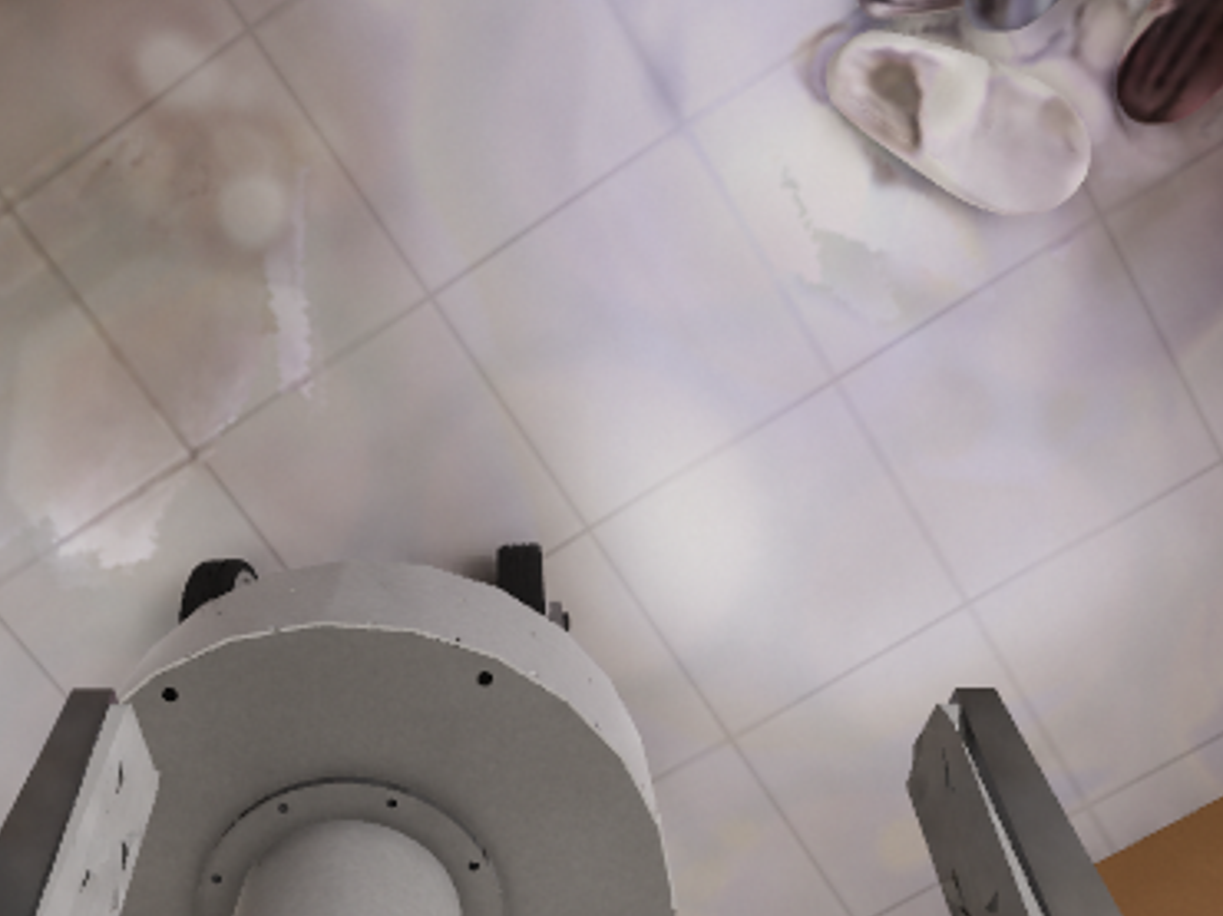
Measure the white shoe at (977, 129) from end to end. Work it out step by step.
True size ~ 27.0 cm
Edge pixels: (831, 56), (1081, 181)
Apparent size = sqrt((1081 - 831)**2 + (181 - 56)**2) = 280 px
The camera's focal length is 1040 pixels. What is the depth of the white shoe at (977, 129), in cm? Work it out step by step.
Depth = focal length * true size / apparent size = 1040 * 27.0 / 280 = 100.3 cm
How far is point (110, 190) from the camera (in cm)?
103.9
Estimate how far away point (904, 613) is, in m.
1.154
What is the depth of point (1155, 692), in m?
1.179
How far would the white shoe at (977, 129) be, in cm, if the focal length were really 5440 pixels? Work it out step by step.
Depth = focal length * true size / apparent size = 5440 * 27.0 / 280 = 524.6 cm
